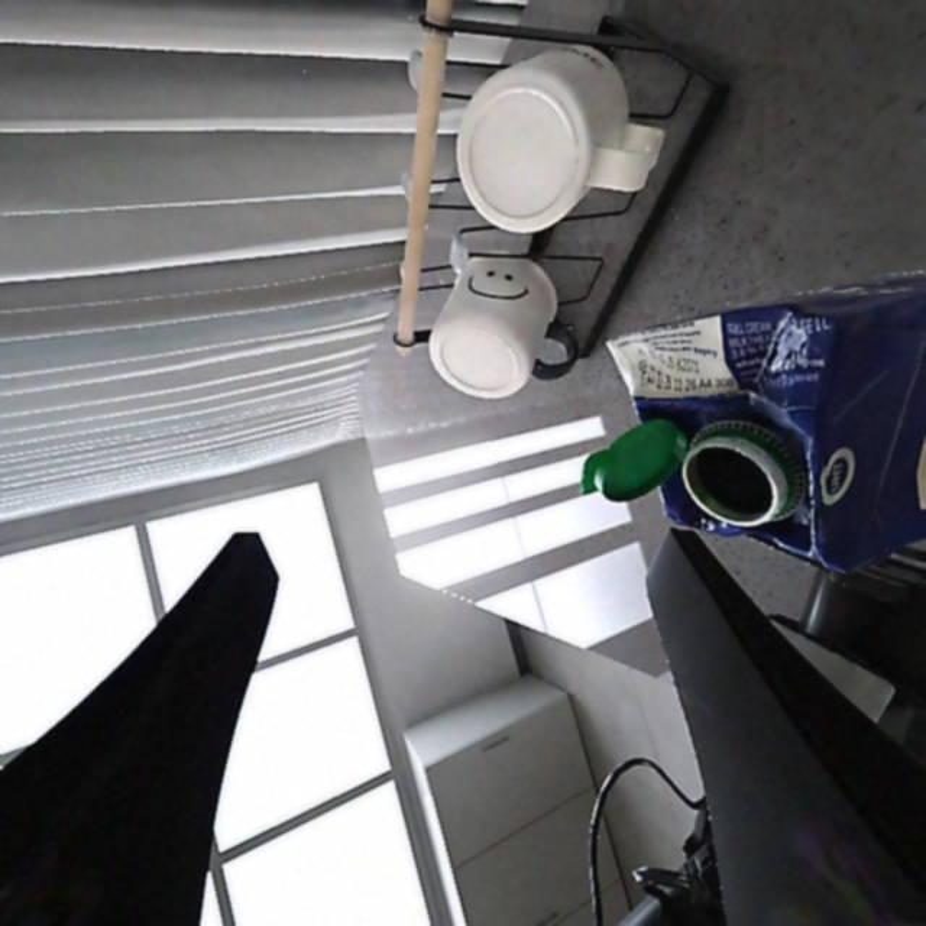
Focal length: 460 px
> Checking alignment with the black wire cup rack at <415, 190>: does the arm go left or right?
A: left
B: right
A: left
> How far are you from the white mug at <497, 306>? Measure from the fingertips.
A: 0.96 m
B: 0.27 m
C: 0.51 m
B: 0.27 m
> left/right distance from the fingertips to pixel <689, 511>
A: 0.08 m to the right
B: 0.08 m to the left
A: 0.08 m to the right
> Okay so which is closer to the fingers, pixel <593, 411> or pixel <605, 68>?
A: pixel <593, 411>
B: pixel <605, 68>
B: pixel <605, 68>
